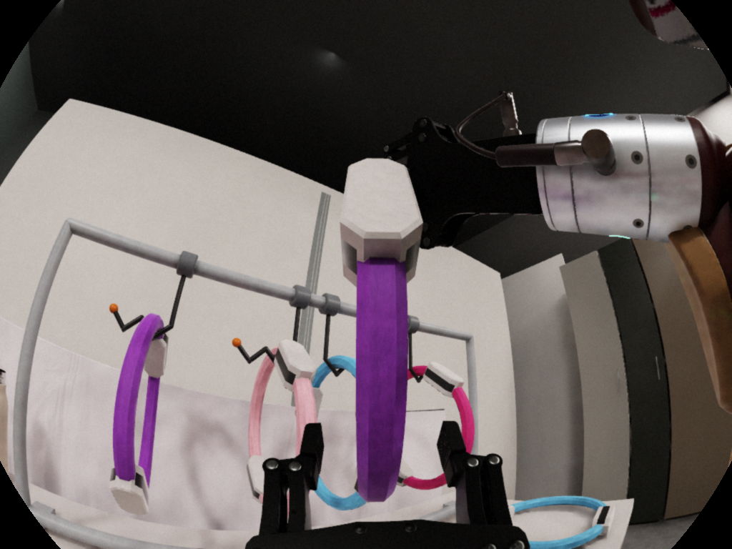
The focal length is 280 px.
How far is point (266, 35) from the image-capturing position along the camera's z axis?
3.929ft

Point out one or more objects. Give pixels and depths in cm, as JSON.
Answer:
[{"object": "blue ring", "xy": [584, 500], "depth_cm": 36.1}, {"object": "rack", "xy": [189, 265], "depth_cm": 37.6}, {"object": "purple ring", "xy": [391, 237], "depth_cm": 11.7}, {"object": "light pink ring", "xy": [296, 379], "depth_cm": 32.8}, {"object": "dark pink ring", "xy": [439, 372], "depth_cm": 52.3}]

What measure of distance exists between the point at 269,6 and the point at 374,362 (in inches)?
74.30

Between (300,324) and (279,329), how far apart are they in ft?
0.267

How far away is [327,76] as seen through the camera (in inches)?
59.14

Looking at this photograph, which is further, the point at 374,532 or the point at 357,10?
the point at 357,10

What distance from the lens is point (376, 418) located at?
108 millimetres

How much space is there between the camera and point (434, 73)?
1451 millimetres

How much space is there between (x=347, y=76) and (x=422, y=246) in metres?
1.827

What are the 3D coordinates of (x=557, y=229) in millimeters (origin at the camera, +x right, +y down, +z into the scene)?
(93, -22, 114)

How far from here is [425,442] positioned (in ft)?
2.627

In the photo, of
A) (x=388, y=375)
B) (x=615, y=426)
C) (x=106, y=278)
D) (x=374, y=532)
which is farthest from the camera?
(x=615, y=426)

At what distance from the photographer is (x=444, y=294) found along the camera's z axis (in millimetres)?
1489

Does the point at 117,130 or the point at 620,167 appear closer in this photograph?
the point at 620,167

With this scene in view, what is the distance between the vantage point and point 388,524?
6.6 centimetres

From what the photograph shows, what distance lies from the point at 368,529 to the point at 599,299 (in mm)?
2034

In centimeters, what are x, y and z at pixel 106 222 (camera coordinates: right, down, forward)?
(-85.2, -17.0, 64.0)

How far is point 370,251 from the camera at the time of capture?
12.2 centimetres
